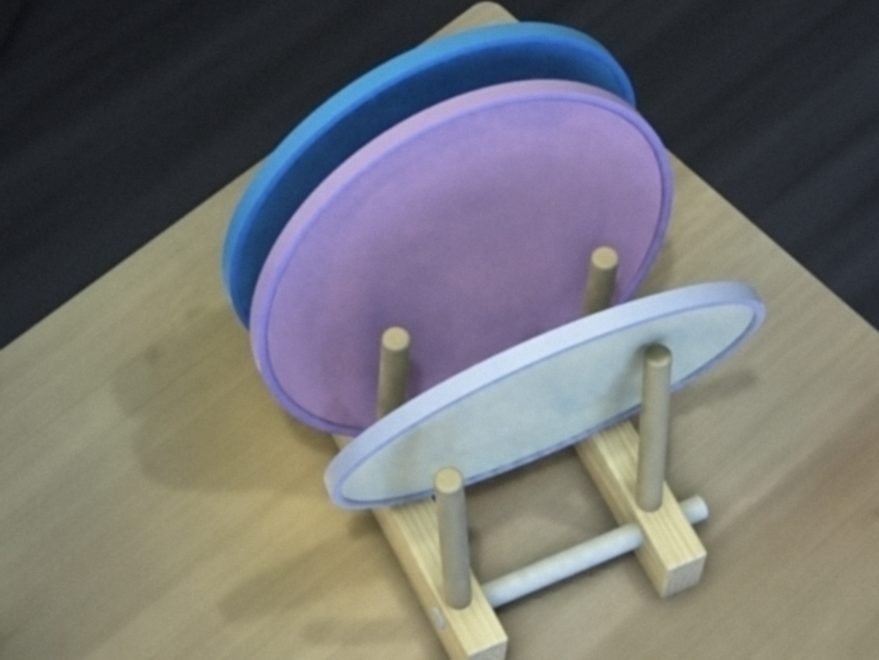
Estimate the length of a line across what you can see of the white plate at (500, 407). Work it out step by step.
True size ≈ 11.5 cm
Opposite edges: (327, 489), (760, 300)
Apparent size = √((760 - 327)² + (489 - 300)²) = 472 px
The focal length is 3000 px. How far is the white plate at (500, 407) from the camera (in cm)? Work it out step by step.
Depth = focal length × true size / apparent size = 3000 × 11.5 / 472 = 73.1 cm
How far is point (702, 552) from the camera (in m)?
0.793
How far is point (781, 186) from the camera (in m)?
1.982
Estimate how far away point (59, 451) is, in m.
0.812
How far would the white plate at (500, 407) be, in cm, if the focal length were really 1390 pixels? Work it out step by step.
Depth = focal length × true size / apparent size = 1390 × 11.5 / 472 = 33.9 cm
